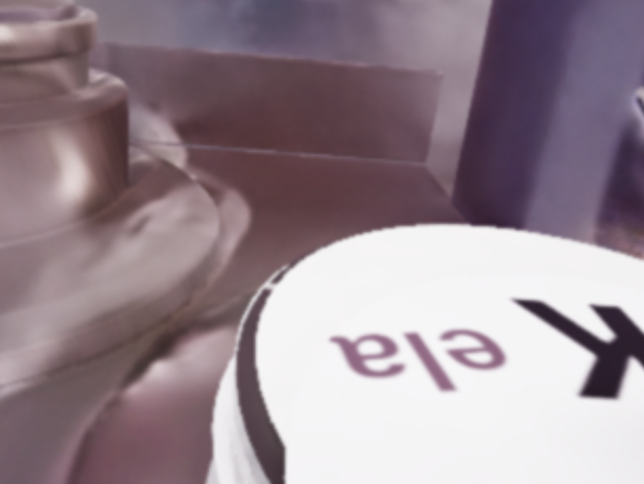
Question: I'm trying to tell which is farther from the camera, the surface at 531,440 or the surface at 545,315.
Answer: surface at 545,315

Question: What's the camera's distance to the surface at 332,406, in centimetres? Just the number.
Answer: 10.4

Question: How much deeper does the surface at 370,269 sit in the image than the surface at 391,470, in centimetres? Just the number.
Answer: 6.3

